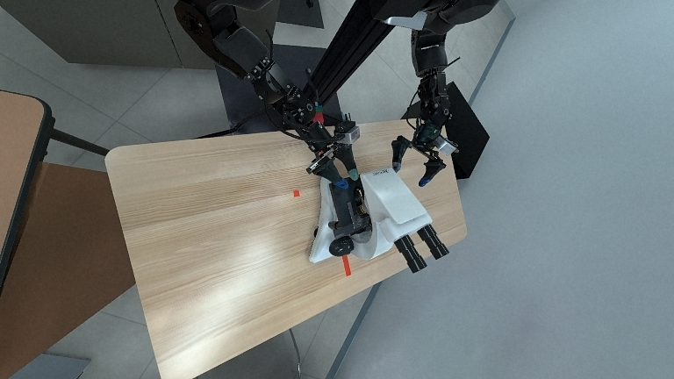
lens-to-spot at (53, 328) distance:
603 millimetres
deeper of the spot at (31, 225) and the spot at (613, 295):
The spot at (613, 295)
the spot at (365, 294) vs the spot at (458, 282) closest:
The spot at (458, 282)
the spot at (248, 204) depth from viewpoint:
611 millimetres
